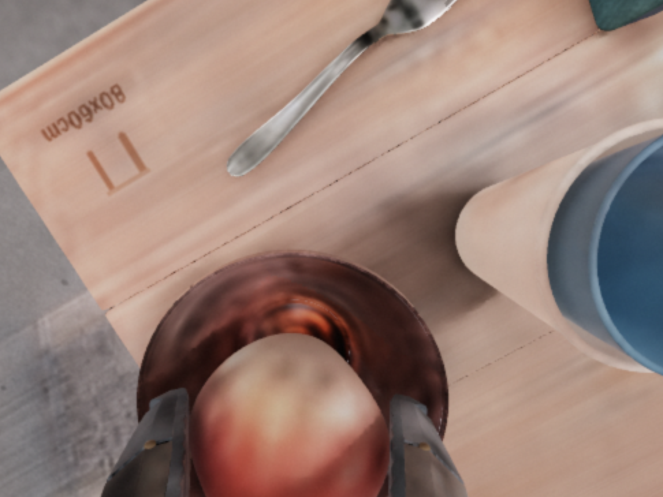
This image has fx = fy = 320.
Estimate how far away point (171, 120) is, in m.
0.19
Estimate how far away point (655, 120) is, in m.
0.10
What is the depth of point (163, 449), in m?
0.09
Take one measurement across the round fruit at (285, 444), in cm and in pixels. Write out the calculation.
True span: about 6.7 cm
Edges: (202, 486), (374, 400)
Span in pixels = sqrt((374 - 202)^2 + (486 - 400)^2) = 192 px
